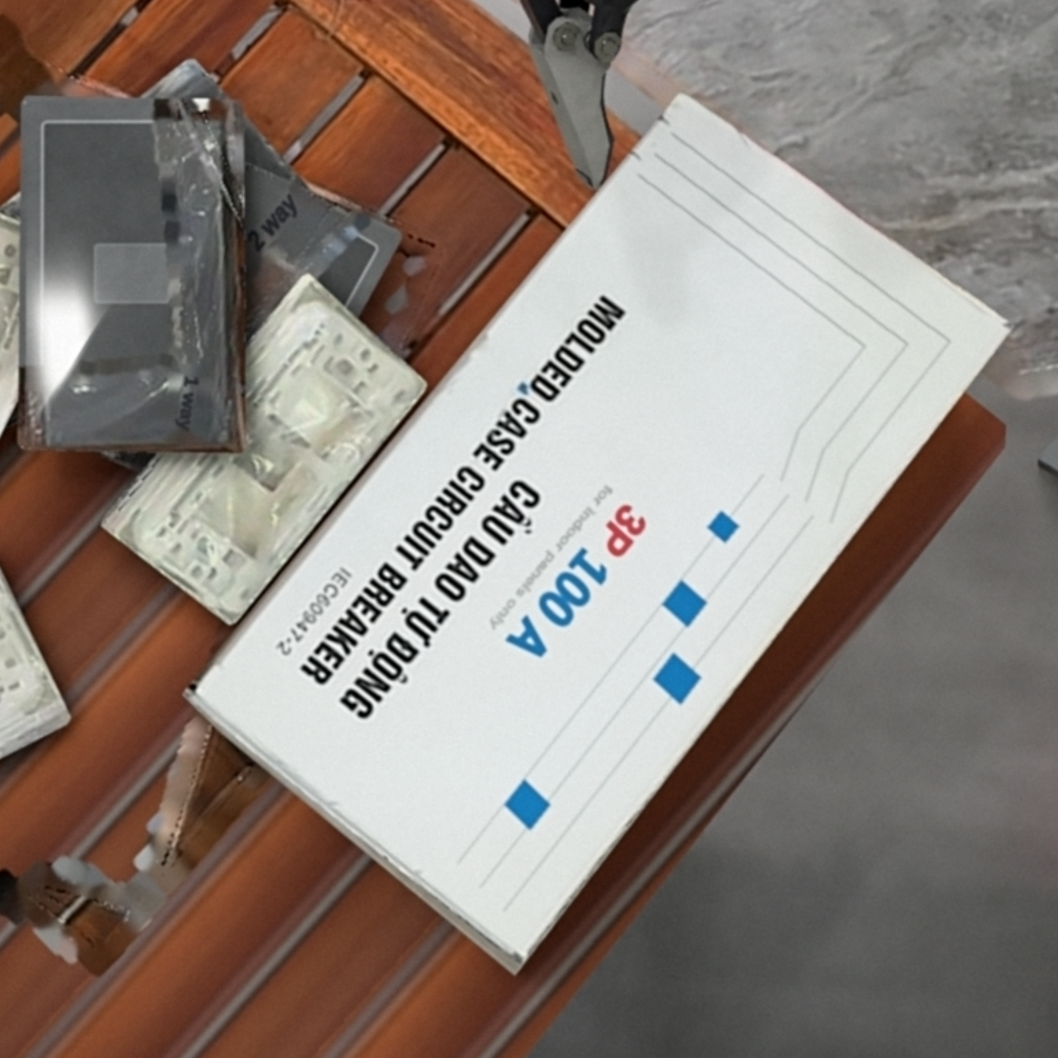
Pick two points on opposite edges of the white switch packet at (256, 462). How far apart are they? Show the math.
Physical size ≈ 12.6 cm
Edges: (165, 574), (367, 329)
Apparent size = √((367 - 165)² + (574 - 329)²) = 318 px
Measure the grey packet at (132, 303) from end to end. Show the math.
Physical size ≈ 13.9 cm
Edges: (131, 451), (135, 97)
Apparent size = √((135 - 131)² + (451 - 97)²) = 354 px
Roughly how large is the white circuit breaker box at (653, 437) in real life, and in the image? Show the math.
Physical size ≈ 29.9 cm
Edges: (347, 836), (837, 200)
Apparent size = √((837 - 347)² + (836 - 200)²) = 803 px
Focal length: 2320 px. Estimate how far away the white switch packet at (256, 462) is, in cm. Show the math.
Depth = focal length · physical size / apparent size = 2320 · 12.6 / 318 = 91.9 cm
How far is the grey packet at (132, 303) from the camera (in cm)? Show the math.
Depth = focal length · physical size / apparent size = 2320 · 13.9 / 354 = 91.1 cm
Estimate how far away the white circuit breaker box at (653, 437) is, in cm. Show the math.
Depth = focal length · physical size / apparent size = 2320 · 29.9 / 803 = 86.4 cm
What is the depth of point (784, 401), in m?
0.860
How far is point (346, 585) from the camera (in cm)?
85.1
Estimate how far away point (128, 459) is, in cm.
92.9
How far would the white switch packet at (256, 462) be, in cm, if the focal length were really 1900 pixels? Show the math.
Depth = focal length · physical size / apparent size = 1900 · 12.6 / 318 = 75.3 cm
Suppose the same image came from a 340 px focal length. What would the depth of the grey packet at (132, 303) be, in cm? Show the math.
Depth = focal length · physical size / apparent size = 340 · 13.9 / 354 = 13.4 cm
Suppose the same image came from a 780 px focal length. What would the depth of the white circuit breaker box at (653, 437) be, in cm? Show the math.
Depth = focal length · physical size / apparent size = 780 · 29.9 / 803 = 29.0 cm
